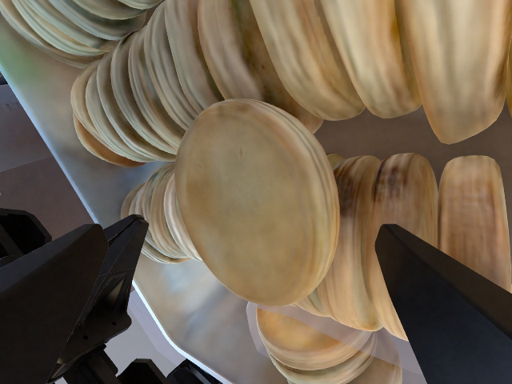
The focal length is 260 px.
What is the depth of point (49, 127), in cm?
25.3
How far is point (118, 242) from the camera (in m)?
0.158
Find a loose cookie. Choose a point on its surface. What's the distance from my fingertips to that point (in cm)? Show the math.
Where the fingertips would meet: at (241, 236), depth ≈ 8.3 cm
Loose cookie: at (262, 221), depth ≈ 10.5 cm
Ahead = object depth - fingertip depth = 10.5 - 8.3 = 2.2 cm
Right of the fingertips ≈ 0.7 cm
Down from the fingertips ≈ -0.3 cm
Straight-line distance = √(ahead² + right² + down²) = √(2.2² + 0.7² + (-0.3)²) = 2.3 cm
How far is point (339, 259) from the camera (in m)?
0.115
